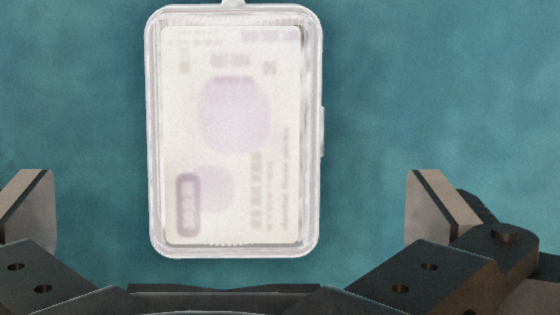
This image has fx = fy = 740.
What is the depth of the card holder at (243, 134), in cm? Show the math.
Actual size ≈ 5.8 cm
Edge pixels: (146, 107), (321, 103)
Size in the image = √((321 - 146)² + (107 - 103)²) = 175 px
Distance = focal length × actual size / size in the image = 740 × 5.8 / 175 = 24.5 cm
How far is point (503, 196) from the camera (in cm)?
27.8
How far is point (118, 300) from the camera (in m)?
0.094
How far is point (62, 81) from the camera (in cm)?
26.8
